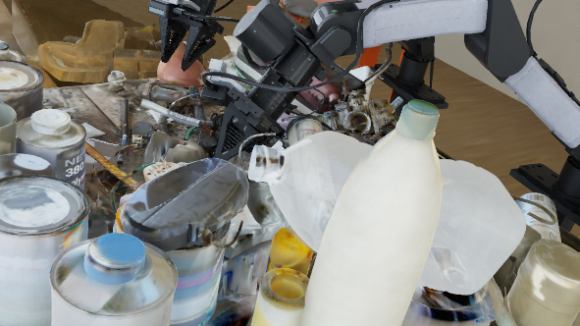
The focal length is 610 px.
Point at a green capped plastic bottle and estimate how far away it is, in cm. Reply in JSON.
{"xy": [375, 296], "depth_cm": 54.3}
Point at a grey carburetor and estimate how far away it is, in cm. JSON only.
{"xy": [351, 123], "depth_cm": 100.5}
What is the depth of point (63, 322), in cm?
48.2
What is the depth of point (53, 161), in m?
0.76
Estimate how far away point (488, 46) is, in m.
0.87
